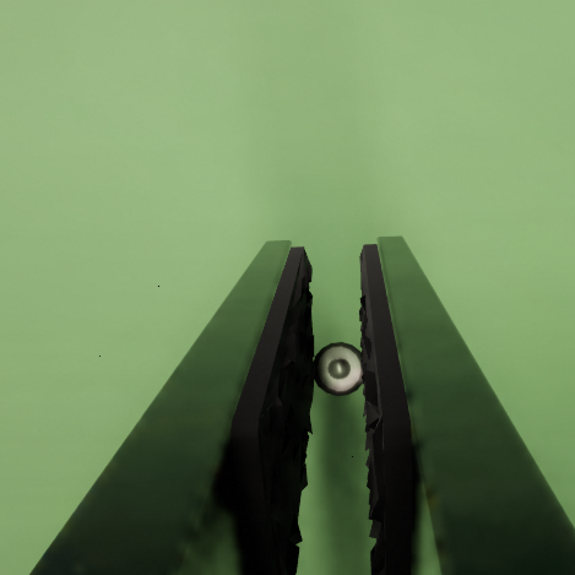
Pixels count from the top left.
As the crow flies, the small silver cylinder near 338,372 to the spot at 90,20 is 13cm.
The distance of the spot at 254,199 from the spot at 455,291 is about 5cm.
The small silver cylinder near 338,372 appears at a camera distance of 9cm.
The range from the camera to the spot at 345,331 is 14cm.
